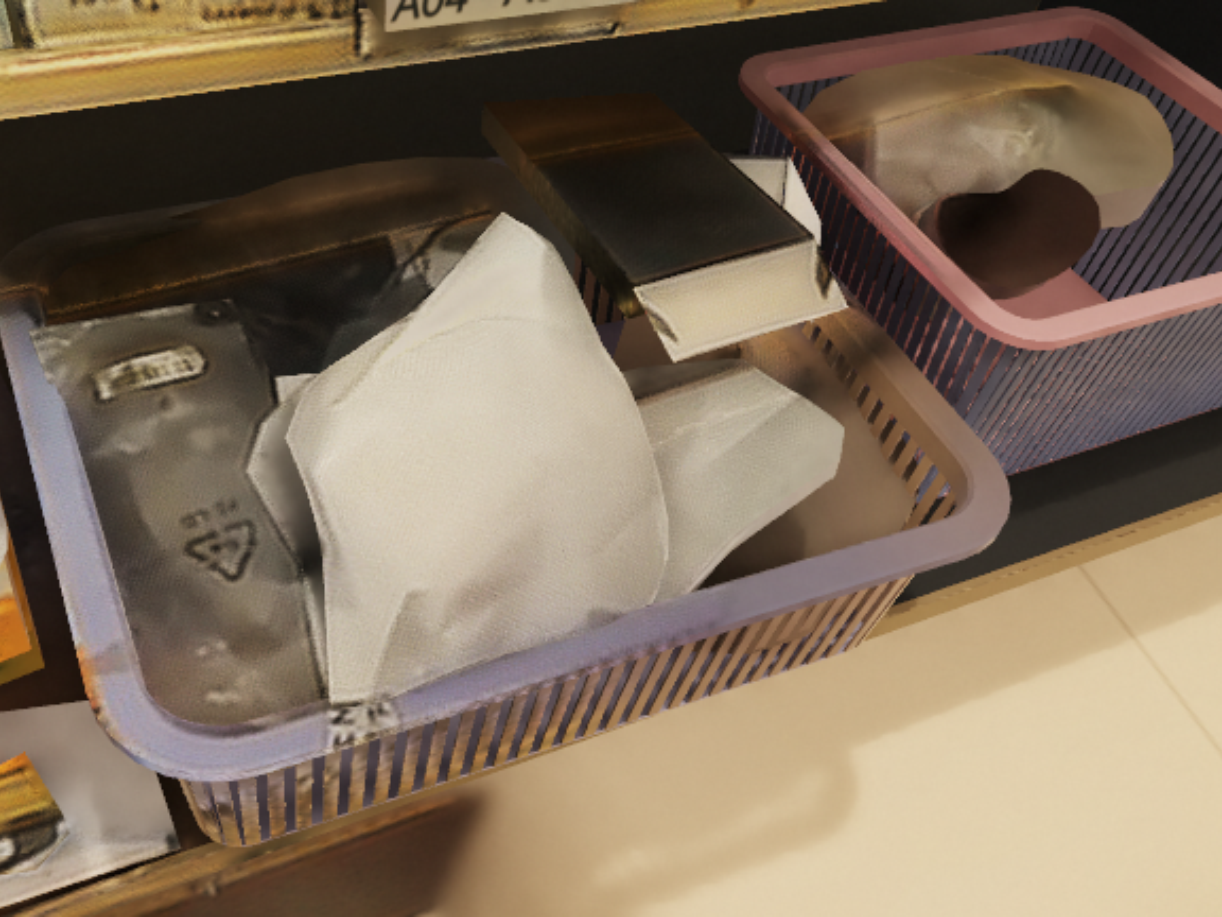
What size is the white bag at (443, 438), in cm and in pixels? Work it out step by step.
True span ≈ 13.3 cm
Edge pixels: (402, 318), (516, 651)
Apparent span = √((516 - 402)² + (651 - 318)²) = 352 px
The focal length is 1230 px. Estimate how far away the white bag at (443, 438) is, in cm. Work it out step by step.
Depth = focal length × true span / apparent span = 1230 × 13.3 / 352 = 46.5 cm
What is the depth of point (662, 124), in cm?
56.9
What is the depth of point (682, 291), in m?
0.48
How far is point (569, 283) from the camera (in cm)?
50.9
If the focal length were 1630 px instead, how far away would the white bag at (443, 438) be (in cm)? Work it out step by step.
Depth = focal length × true span / apparent span = 1630 × 13.3 / 352 = 61.6 cm
